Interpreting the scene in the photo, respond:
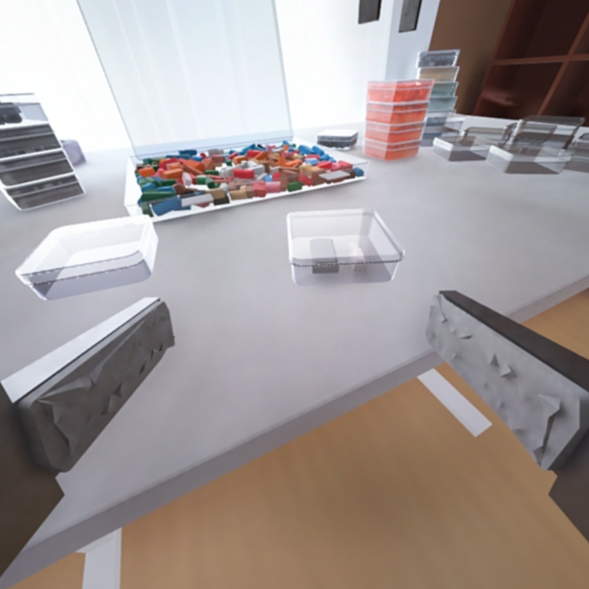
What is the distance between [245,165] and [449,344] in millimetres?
273

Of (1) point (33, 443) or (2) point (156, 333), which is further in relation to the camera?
(2) point (156, 333)

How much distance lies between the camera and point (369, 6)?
0.19m

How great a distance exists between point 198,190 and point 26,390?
220 millimetres

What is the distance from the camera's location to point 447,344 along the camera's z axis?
0.206ft

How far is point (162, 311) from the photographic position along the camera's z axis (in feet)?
0.23

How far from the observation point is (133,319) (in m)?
0.06

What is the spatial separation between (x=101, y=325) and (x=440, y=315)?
83mm

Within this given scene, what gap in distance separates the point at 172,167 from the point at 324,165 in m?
0.16

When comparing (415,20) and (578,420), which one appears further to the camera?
(415,20)

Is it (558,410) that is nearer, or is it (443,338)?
(558,410)

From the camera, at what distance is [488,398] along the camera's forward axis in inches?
1.94

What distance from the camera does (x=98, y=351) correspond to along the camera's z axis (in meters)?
0.05

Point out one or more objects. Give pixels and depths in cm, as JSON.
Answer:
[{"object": "small clear plastic box", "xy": [364, 259], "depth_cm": 11.7}, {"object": "empty clear small box", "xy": [110, 243], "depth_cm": 13.5}]

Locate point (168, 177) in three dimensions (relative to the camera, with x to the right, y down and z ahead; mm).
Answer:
(-128, -118, 248)

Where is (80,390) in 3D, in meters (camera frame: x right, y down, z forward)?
(-0.037, 0.017, 0.043)

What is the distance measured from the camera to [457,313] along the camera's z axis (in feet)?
0.20

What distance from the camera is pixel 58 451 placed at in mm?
39
